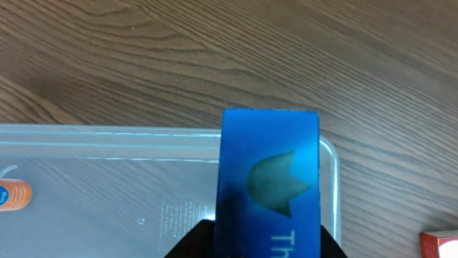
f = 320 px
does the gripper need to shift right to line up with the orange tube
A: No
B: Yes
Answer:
A
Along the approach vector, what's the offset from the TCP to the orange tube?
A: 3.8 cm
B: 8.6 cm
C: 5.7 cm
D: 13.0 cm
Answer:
D
